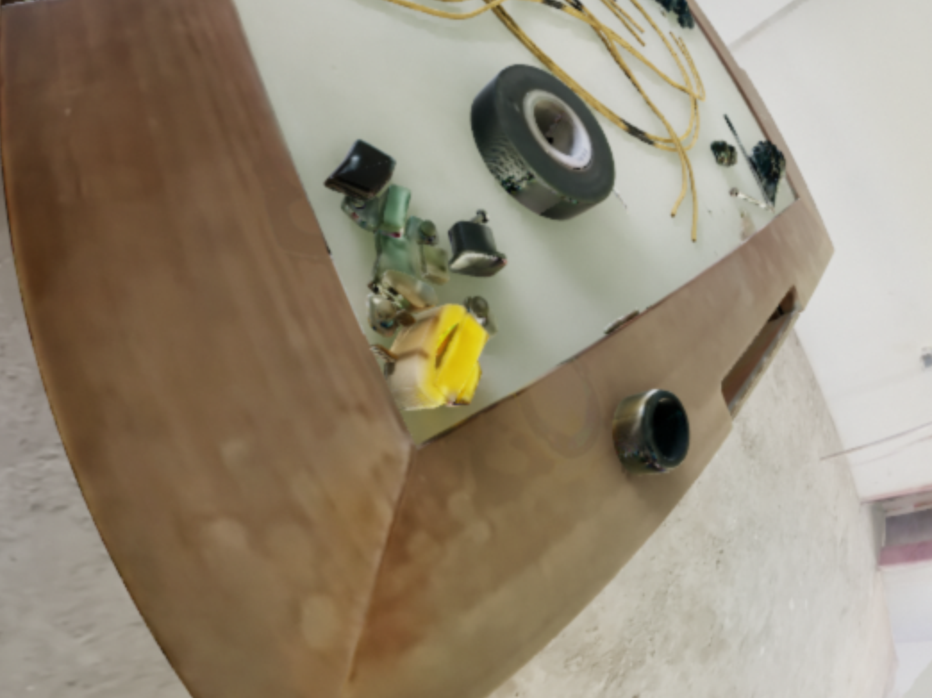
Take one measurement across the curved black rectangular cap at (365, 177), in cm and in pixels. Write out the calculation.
True size ~ 1.7 cm
Edges: (342, 160), (382, 189)
Apparent size = sqrt((382 - 342)**2 + (189 - 160)**2) = 49 px
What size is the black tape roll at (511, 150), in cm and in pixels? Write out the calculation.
True size ~ 7.1 cm
Edges: (489, 82), (594, 205)
Apparent size = sqrt((594 - 489)**2 + (205 - 82)**2) = 162 px
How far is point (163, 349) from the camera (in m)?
0.120
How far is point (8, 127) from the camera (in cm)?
11.1
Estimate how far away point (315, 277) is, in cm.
15.1
